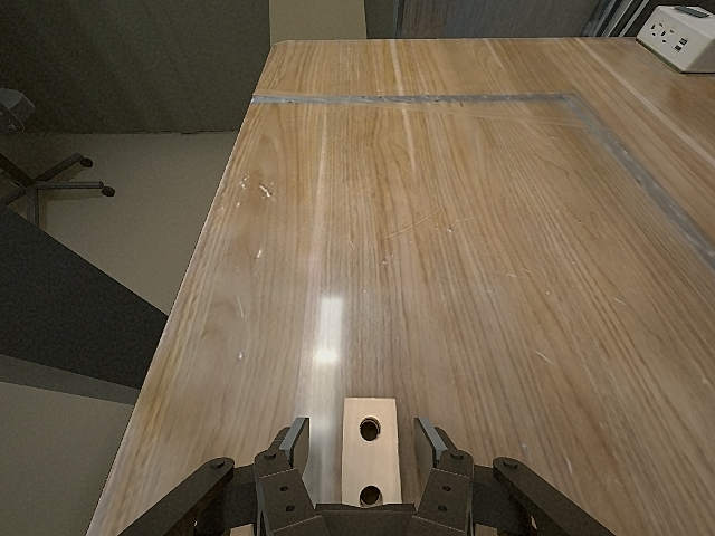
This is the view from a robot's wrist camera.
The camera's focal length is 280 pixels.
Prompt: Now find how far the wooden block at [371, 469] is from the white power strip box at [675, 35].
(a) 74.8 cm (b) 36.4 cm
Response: a

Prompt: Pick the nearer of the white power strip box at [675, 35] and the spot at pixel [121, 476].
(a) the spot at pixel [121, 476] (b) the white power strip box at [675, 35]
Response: a

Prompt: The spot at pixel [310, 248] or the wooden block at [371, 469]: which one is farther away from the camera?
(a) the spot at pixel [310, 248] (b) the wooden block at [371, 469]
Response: a

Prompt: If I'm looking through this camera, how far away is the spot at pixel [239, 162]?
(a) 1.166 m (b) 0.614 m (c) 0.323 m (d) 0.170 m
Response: c

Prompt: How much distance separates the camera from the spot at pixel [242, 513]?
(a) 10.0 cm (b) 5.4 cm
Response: a

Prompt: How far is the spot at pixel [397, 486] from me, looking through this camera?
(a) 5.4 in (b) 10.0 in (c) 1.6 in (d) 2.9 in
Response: a

